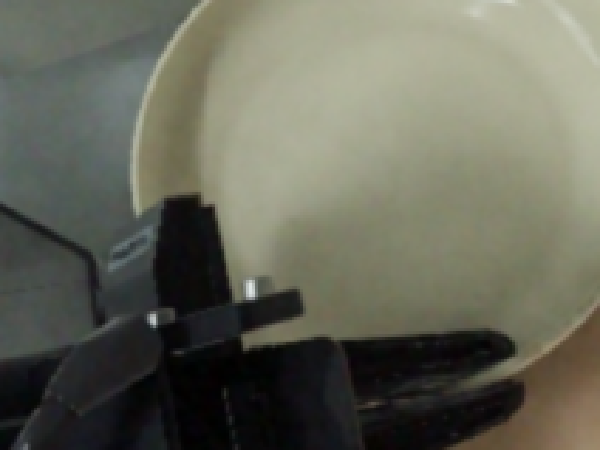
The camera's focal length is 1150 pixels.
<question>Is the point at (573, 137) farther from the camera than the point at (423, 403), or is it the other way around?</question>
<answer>point at (573, 137)</answer>
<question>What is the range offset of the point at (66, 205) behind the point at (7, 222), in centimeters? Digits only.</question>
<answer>25.9</answer>
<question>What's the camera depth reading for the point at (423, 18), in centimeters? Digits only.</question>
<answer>34.4</answer>
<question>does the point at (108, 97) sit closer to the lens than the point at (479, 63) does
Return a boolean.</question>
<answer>false</answer>
